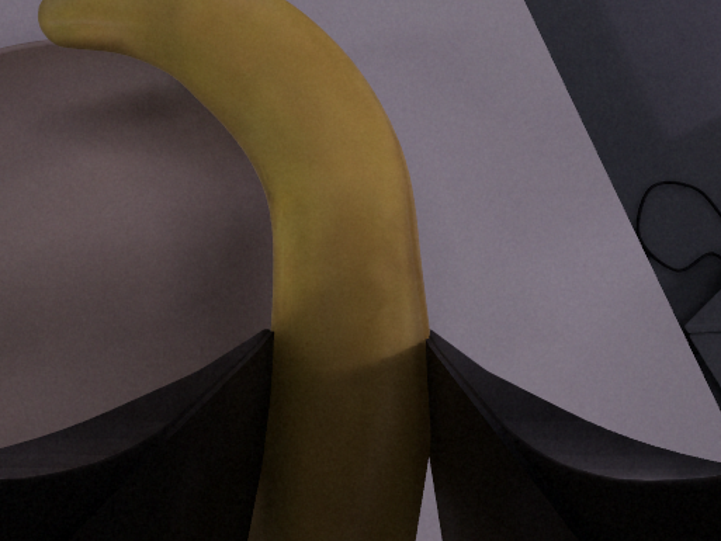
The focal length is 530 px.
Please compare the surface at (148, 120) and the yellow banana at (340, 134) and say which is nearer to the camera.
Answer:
the yellow banana at (340, 134)
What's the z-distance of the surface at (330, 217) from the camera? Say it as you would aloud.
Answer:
one hundred nineteen millimetres
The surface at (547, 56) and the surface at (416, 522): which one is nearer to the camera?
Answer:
the surface at (416, 522)
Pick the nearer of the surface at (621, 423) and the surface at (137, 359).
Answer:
the surface at (137, 359)
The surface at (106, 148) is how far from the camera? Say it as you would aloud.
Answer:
two hundred twenty-eight millimetres
